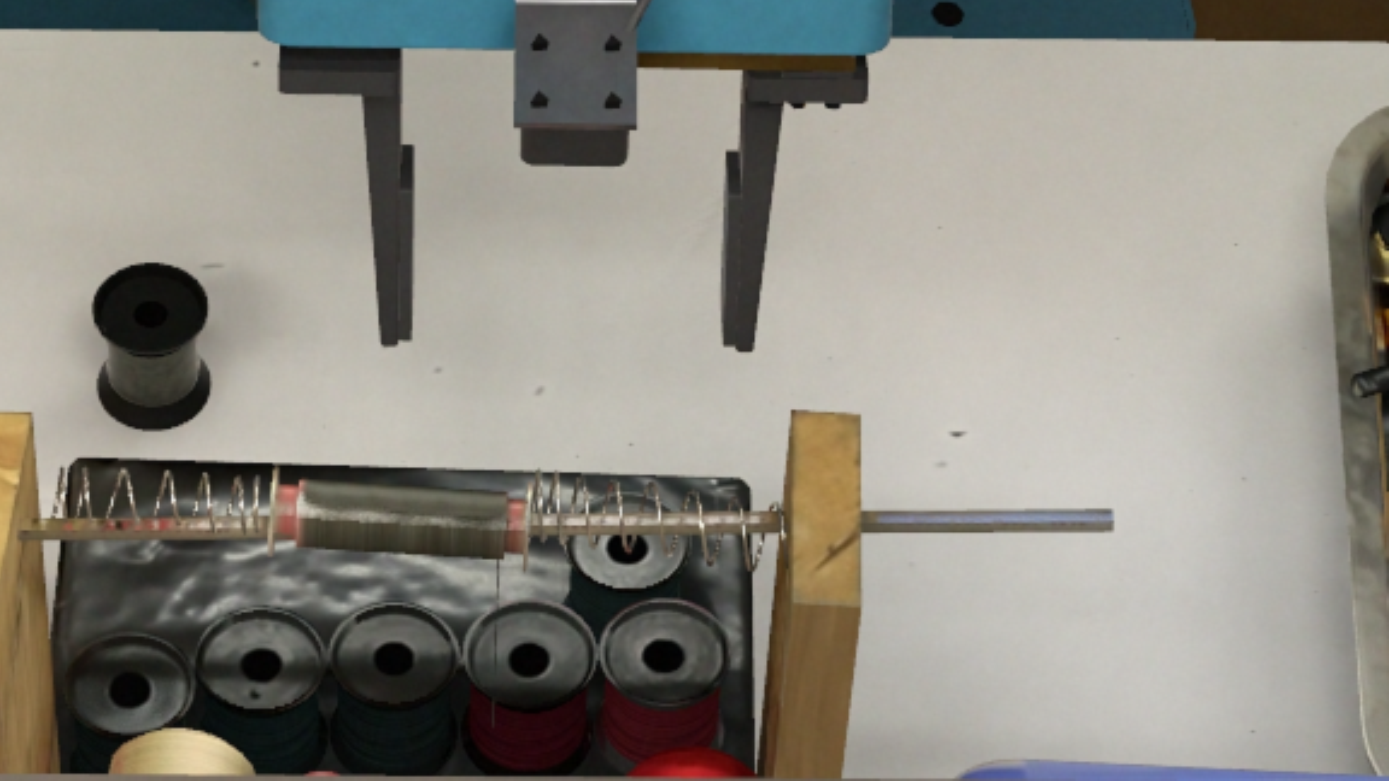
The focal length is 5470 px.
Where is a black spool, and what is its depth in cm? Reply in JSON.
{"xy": [133, 379], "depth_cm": 146.8}
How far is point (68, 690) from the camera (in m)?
1.290
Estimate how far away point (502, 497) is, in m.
1.198
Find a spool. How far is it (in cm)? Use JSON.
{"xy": [531, 733], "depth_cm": 130.3}
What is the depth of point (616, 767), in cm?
132.1
